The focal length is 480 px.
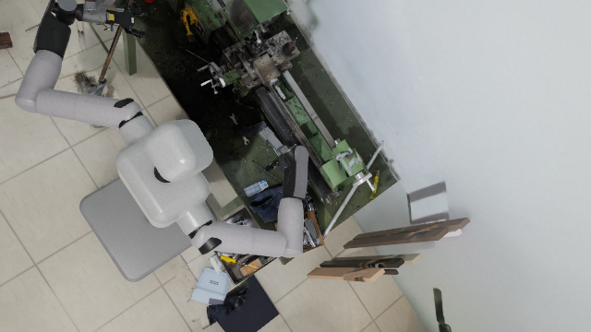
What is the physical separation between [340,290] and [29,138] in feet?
6.18

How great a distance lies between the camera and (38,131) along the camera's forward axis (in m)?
2.49

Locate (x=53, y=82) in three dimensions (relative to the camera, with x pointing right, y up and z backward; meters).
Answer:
(-0.757, 0.261, -1.497)

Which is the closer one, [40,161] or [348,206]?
[348,206]

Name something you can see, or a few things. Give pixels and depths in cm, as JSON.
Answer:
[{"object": "lathe carriage", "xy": [247, 56], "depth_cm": 180.5}, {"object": "green tailstock", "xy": [338, 168], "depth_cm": 184.2}, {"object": "brown parts box", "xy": [313, 219], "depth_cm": 194.8}, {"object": "open tool drawer", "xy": [235, 278], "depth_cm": 201.4}]

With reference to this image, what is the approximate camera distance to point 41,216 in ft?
7.93

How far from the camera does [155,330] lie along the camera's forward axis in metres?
2.47

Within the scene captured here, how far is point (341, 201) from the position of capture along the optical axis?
2.06 m

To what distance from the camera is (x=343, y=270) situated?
7.698 ft

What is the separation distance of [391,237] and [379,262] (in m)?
0.28

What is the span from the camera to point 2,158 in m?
2.42

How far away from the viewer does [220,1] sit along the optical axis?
1.78 meters

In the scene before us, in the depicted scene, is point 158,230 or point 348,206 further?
point 158,230

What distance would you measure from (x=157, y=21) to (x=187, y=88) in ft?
1.02

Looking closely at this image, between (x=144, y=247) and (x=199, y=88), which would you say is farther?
(x=144, y=247)

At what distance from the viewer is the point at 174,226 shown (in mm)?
2355

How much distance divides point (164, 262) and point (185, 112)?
0.80 m

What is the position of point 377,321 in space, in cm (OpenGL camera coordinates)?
(48.3, -92.0, -283.3)
